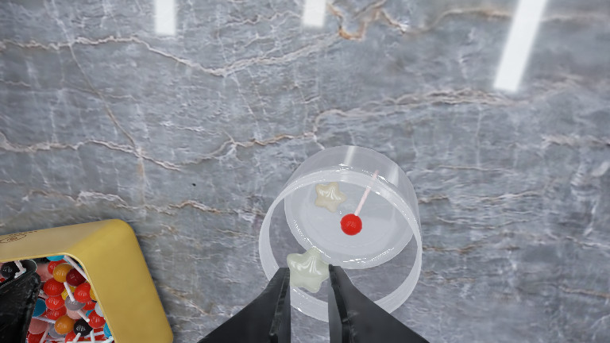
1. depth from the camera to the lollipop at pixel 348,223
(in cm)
23.6 cm
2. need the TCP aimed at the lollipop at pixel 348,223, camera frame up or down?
Up
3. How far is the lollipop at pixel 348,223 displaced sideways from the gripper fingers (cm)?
Right: 2.3 cm
